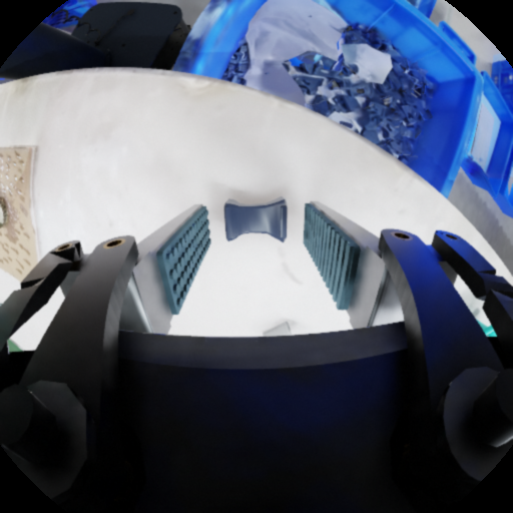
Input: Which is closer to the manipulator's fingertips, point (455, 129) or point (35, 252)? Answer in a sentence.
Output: Out of point (455, 129) and point (35, 252), the TCP is closer to point (35, 252).
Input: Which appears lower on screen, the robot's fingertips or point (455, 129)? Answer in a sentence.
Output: The robot's fingertips are lower in the image.
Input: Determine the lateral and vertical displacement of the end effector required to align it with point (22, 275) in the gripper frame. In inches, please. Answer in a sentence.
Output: Aligning the claw with point (22, 275) in the gripper's frame takes 10.3 inches left and 1.8 inches down.
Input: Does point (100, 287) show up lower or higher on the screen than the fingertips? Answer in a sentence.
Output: Point (100, 287) is lower in the photo.
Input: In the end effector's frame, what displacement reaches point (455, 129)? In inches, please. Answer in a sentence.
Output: It's 12.5 inches right, 5.1 inches up and 6.1 inches forward in the gripper's frame.
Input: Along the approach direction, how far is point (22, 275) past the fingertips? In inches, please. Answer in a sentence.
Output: Projected onto the approach axis, the distance from the fingertips to point (22, 275) comes to 0.5 inches.
